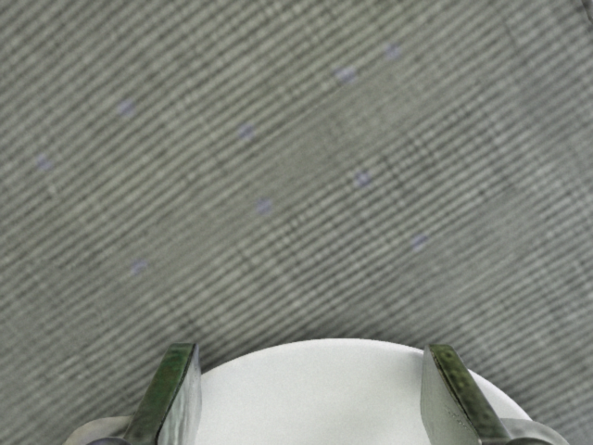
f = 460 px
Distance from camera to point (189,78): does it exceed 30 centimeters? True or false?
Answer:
false
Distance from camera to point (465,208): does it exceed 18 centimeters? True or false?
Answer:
false
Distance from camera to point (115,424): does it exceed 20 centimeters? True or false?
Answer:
false
